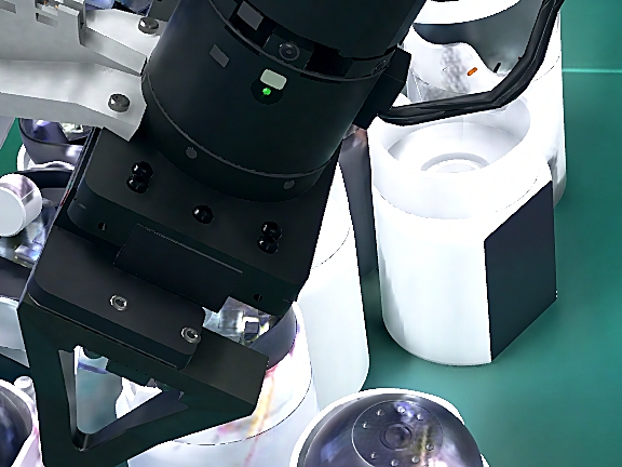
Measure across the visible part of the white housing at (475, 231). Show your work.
Real span ~ 9.1 cm
Opposite edges: (377, 240), (553, 225)
Span in the image = sqrt((553 - 377)**2 + (240 - 225)**2) = 177 px
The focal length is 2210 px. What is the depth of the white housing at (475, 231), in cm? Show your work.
Distance = focal length * real span / span in the image = 2210 * 9.1 / 177 = 113.6 cm
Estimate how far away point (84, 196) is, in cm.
57.5
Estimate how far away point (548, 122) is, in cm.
118.8
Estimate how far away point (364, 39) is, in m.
0.567
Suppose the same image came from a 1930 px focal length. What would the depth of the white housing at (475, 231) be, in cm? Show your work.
Distance = focal length * real span / span in the image = 1930 * 9.1 / 177 = 99.2 cm
